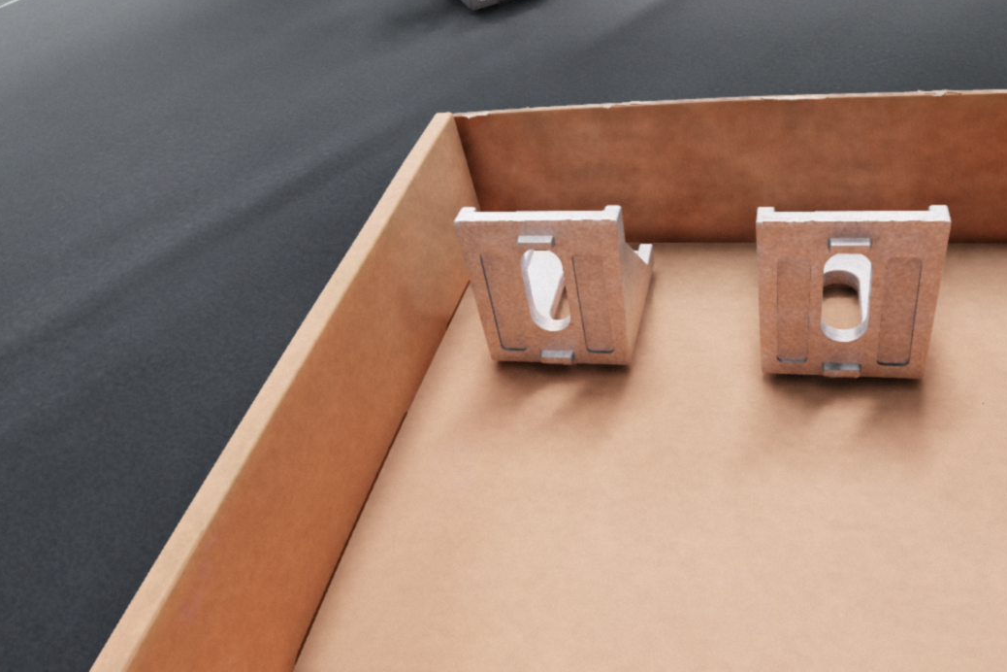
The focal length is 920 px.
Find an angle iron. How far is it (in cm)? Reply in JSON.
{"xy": [792, 344], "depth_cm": 19.5}
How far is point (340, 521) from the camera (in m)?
0.182
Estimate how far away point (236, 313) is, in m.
0.257
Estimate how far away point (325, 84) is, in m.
0.366
